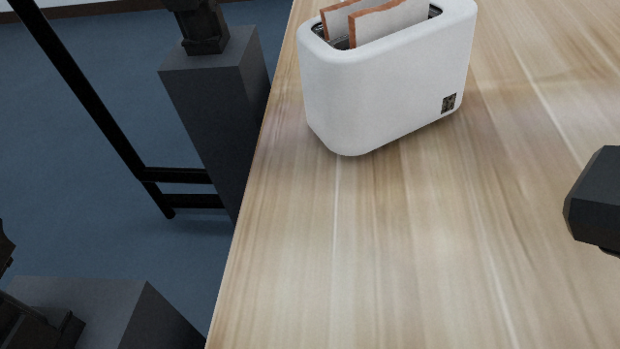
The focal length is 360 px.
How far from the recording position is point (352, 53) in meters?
0.39

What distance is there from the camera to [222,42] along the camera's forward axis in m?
0.60

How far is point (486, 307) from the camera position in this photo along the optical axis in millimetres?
340

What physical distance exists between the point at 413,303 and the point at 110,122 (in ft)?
3.48

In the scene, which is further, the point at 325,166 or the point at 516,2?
the point at 516,2

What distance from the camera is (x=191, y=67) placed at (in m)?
0.58

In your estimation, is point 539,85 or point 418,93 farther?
point 539,85

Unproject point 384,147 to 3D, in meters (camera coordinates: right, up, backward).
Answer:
(0.103, 0.037, -0.501)

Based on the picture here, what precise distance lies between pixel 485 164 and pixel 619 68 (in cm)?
30.7

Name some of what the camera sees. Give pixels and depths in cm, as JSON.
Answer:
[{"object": "white toaster", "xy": [370, 89], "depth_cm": 41.9}]

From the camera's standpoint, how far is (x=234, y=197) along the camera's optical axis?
82.4 cm

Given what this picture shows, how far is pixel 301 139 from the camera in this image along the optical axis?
0.54 m

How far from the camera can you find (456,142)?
489 millimetres

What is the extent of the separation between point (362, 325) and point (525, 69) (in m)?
0.49

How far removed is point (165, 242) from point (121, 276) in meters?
0.18

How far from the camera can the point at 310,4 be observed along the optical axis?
0.86m

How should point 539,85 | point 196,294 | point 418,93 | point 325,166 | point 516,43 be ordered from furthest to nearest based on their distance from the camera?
point 196,294 > point 516,43 > point 539,85 > point 325,166 > point 418,93

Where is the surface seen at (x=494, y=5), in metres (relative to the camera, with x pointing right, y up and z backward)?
(0.379, 0.347, -0.737)
